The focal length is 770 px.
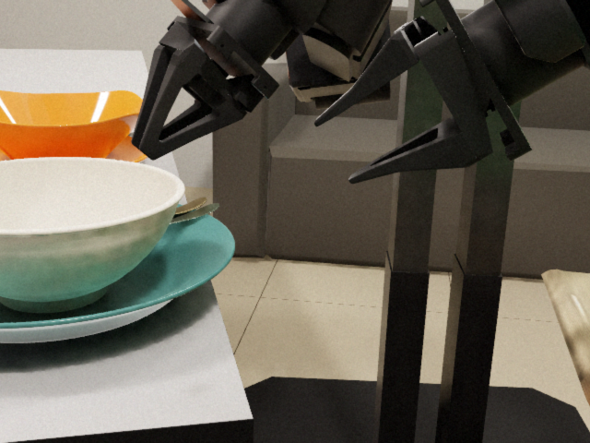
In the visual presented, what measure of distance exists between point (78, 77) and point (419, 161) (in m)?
1.207

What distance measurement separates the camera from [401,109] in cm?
97.0

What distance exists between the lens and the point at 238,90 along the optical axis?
568mm

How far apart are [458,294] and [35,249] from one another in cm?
71.1

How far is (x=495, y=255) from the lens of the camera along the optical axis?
986 mm

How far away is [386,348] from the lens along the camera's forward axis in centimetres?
102.9

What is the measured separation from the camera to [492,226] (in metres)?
0.974

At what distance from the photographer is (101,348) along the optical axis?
44.8 cm

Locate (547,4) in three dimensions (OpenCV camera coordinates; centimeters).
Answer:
(12.8, -11.0, 39.1)

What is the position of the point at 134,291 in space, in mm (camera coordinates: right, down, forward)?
(-106, 46, 511)

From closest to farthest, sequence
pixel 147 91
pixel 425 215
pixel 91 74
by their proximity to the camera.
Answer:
pixel 147 91 → pixel 425 215 → pixel 91 74

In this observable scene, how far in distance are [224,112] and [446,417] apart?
666mm

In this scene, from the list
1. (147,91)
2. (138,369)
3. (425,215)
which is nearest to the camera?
(138,369)

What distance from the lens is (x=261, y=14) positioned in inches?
22.33

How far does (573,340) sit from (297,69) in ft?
1.299

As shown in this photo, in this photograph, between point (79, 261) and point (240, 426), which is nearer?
point (240, 426)

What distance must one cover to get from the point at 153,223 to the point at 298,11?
0.214 meters

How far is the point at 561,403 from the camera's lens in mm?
1368

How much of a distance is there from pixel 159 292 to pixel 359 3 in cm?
27.2

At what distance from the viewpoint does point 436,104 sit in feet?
3.052

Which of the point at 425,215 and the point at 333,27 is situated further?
the point at 425,215

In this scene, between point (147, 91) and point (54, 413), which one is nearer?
point (54, 413)

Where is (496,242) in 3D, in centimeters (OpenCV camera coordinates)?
(25.7, 2.6, 98.1)
